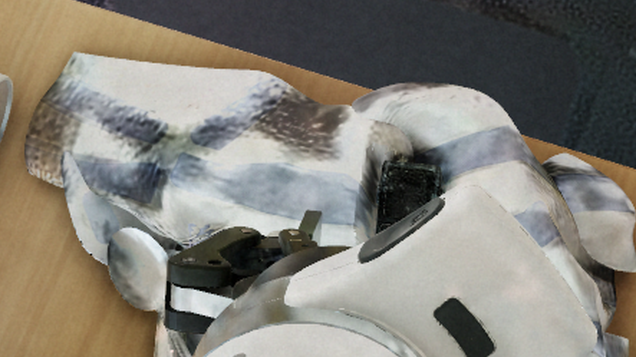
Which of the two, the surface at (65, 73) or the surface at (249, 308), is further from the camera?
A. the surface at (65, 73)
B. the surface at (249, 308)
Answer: A
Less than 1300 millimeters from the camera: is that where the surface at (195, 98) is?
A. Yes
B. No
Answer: A
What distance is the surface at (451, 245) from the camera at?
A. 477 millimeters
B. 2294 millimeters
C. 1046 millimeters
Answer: A
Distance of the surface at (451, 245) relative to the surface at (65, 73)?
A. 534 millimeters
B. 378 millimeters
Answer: B
